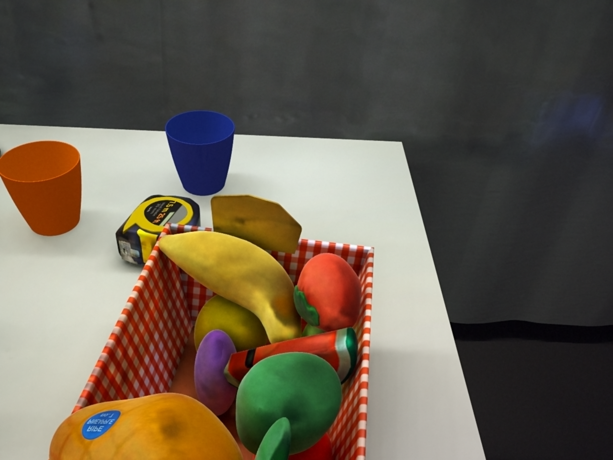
distance camera to the blue cup near (196, 164) (centimeters) = 64.9
the orange cup near (36, 191) depth estimate (centimeters) = 56.7
3D distance between the orange cup near (36, 191) and the plush banana near (274, 300) (centimeters) = 28.4
the plush plum near (216, 388) observed depth (centimeters) = 42.4
range to the plush banana near (274, 300) (centimeters) = 44.1
the plush strawberry near (323, 309) z distance from camera (centimeters) = 40.7
